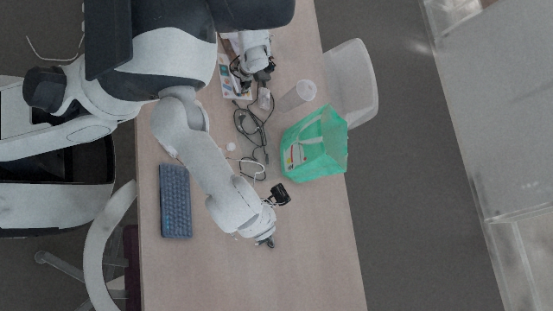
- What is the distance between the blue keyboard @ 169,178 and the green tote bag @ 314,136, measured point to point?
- I'd say 0.58 m.
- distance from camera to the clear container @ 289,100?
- The camera is 2.22 m from the clear container @ 289,100.
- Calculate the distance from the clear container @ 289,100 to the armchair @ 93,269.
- It comes to 1.02 m.
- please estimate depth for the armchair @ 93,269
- Roughly 1.67 m from the viewpoint.
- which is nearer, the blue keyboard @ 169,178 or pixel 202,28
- Pixel 202,28 is nearer.
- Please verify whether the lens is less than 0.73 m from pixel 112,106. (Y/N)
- N
